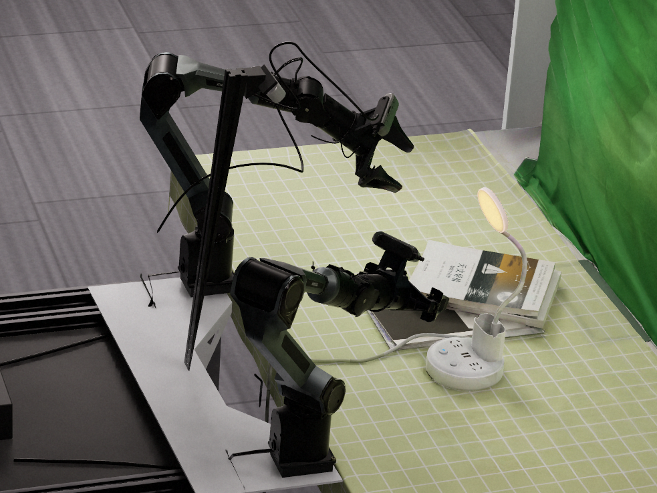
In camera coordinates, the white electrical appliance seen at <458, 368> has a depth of fourteen feet.
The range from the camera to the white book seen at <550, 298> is fifteen feet.
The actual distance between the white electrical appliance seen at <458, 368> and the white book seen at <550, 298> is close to one foot.
